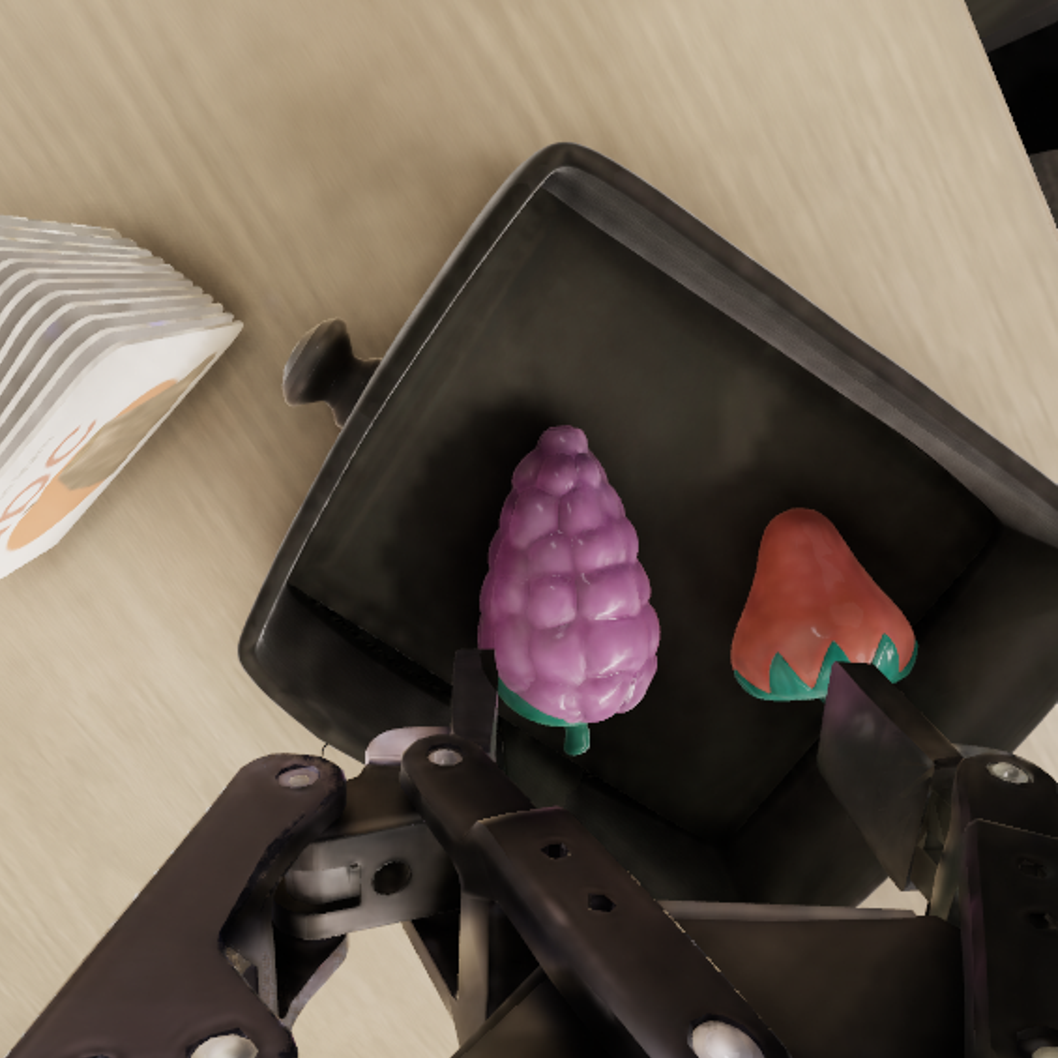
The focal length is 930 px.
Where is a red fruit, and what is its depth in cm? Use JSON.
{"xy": [830, 600], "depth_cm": 22.9}
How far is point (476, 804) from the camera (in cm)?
11.0
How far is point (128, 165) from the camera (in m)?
0.242
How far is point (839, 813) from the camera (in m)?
0.255
